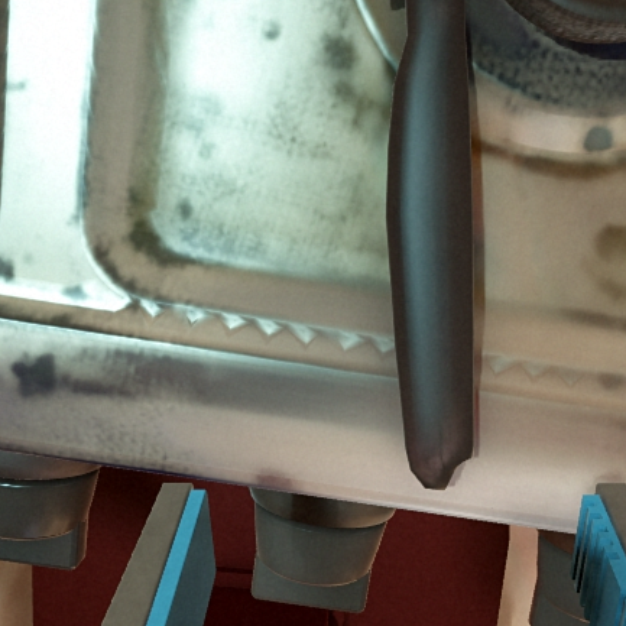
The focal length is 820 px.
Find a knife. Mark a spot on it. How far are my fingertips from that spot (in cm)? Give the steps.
Where the fingertips would meet: pixel (393, 531), depth ~ 16.7 cm
Knife: pixel (415, 135), depth ~ 17.9 cm
Forward = object depth - fingertip depth = 17.9 - 16.7 = 1.2 cm
Right of the fingertips ~ 0.5 cm
Down from the fingertips ~ -8.5 cm
Distance = sqrt(forward**2 + right**2 + down**2) = sqrt(1.2**2 + 0.5**2 + (-8.5)**2) = 8.6 cm
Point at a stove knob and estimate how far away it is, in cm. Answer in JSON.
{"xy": [54, 524], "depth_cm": 25.4}
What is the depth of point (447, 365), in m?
0.19
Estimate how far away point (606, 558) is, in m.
0.15
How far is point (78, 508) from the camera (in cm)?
26.0
